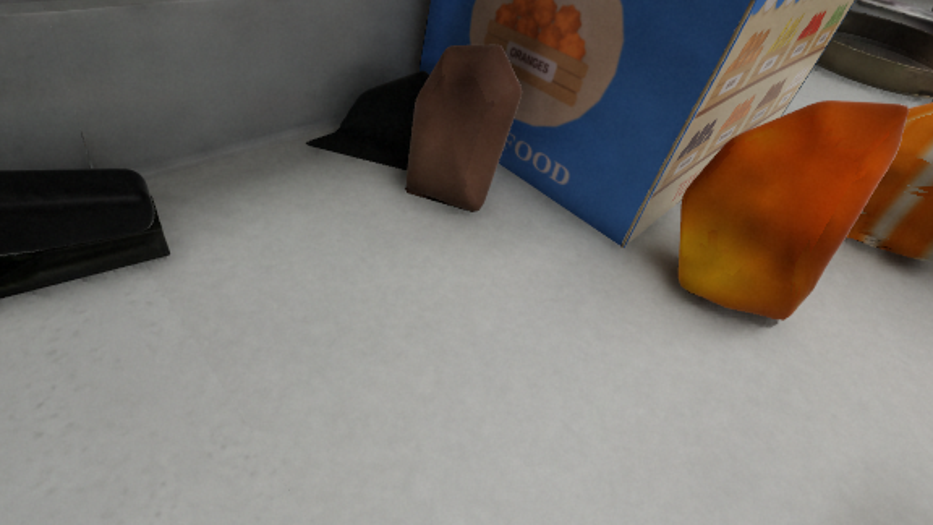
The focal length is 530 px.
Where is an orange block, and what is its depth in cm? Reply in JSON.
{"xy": [770, 266], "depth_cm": 25.7}
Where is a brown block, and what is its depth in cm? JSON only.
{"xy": [481, 112], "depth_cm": 29.2}
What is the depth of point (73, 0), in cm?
24.8
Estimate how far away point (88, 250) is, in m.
0.234
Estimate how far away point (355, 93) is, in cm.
38.6
